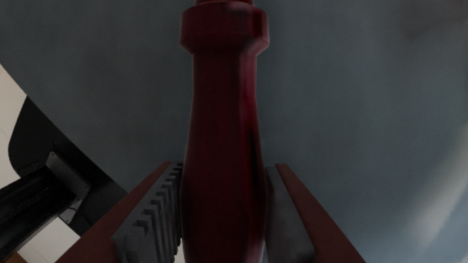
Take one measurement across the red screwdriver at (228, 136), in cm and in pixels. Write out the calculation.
Physical size ≈ 1.7 cm
Opposite edges: (187, 136), (260, 136)
Size in pixels = 260 - 187 = 73 px
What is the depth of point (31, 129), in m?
0.617
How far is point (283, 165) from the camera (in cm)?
6.9
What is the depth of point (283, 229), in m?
0.041
